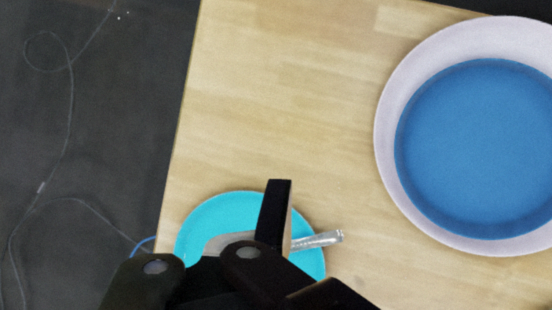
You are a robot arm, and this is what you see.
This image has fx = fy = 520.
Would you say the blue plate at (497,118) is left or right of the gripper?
Right
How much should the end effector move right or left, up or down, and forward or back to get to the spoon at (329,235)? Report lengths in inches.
1.1 inches left, 8.7 inches down, 13.7 inches forward
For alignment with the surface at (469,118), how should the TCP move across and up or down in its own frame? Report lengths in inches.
4.5 inches right, 3.6 inches down
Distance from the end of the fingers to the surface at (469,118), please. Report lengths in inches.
About 15.5 inches
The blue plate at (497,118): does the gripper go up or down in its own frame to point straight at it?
Down
